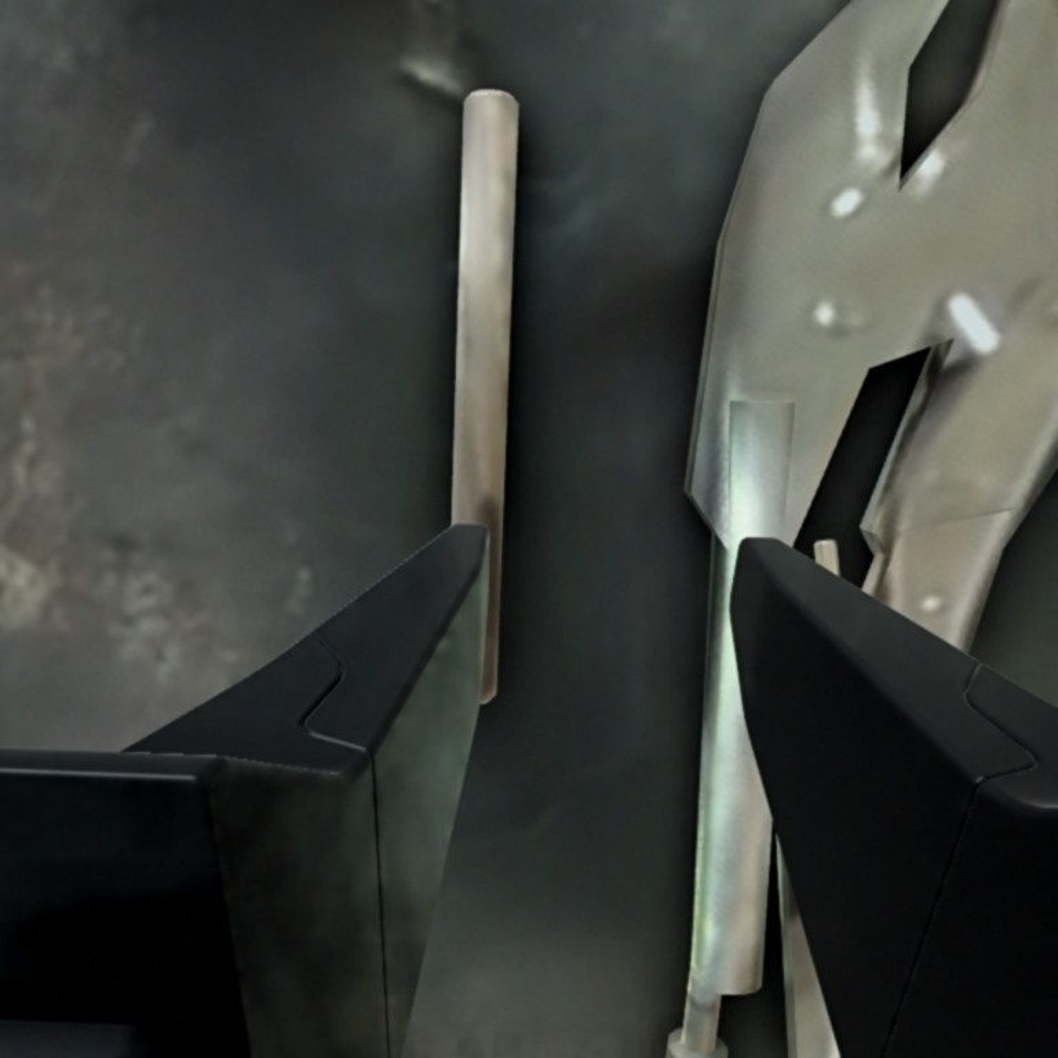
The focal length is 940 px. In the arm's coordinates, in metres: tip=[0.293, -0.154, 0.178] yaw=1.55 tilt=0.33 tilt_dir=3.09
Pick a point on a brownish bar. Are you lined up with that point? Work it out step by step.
Brownish bar: pixel (485, 332)
Where the gripper would land: (575, 492)
Gap right in the picture: about -0.019 m
Gap up in the picture: about 0.031 m
Picture right, in the arm's axes = (cos(yaw), sin(yaw)) = (cos(1.55), sin(1.55)) = (0.021, 1.000)
Picture up, in the arm's axes = (-sin(yaw), cos(yaw)) = (-1.000, 0.021)
Move = gap right * picture right + gap up * picture up = -0.019 * (0.021, 1.000) + 0.031 * (-1.000, 0.021) = (-0.031, -0.018) m
New position = tip + move = (0.293, -0.154) + (-0.031, -0.018) = (0.262, -0.172) m
Length of the move = sqrt((-0.031)^2 + (-0.018)^2) = 0.036 m
Lined up (within 0.02 m)? 0.036 >= 0.02, so no
